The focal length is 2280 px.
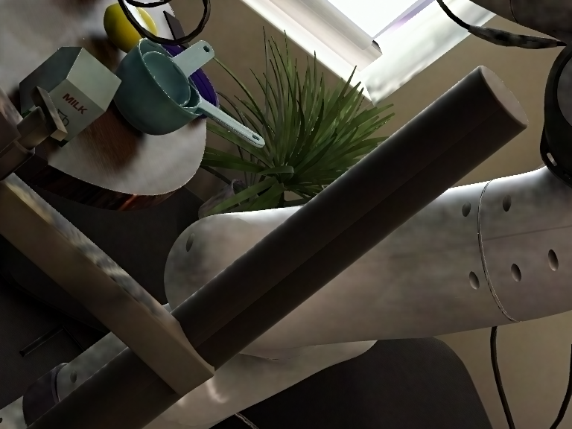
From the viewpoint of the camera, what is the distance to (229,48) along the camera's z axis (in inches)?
138.82

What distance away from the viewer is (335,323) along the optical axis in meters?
1.730

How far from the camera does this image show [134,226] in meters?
3.472

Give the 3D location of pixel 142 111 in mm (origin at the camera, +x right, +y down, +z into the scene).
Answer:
(-135, -97, 2146)

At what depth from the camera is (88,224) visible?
338.0 cm

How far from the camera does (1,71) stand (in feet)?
6.596

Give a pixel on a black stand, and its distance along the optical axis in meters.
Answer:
(59, 328), 3.369 meters

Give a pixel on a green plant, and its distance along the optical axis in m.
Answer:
(319, 150), 3.381 m

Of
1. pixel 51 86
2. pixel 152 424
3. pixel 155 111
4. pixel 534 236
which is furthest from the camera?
pixel 155 111

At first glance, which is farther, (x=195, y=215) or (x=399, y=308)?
(x=195, y=215)

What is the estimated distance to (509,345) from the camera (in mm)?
3806

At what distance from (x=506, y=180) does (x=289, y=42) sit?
6.106 ft

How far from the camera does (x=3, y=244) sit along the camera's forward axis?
129.30 inches

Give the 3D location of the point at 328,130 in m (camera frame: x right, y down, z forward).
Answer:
(0.066, -0.131, 3.566)

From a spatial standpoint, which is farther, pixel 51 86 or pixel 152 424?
pixel 51 86

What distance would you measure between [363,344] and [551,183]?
0.853ft

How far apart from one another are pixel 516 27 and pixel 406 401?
653mm

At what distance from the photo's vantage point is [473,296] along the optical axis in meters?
1.699

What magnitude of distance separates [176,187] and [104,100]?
20.7 cm

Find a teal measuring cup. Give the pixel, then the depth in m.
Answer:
[217, 115], 2.185 m
